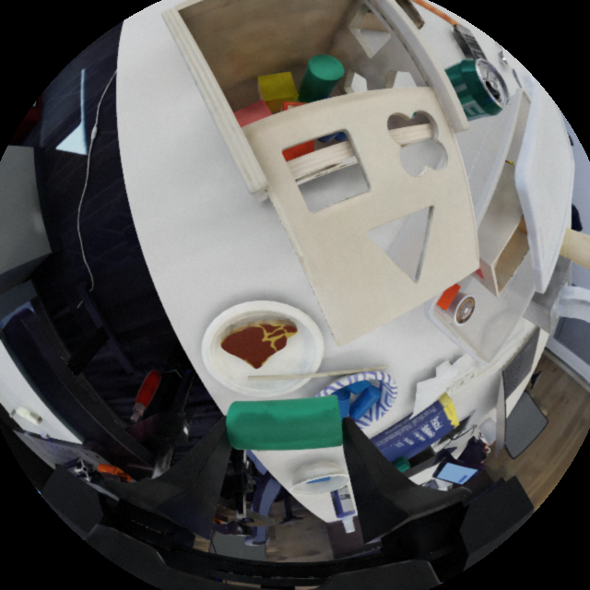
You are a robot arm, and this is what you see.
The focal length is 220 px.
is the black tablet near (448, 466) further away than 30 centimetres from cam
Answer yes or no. yes
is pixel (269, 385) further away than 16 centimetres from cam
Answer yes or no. yes
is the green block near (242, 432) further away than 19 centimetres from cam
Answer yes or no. no
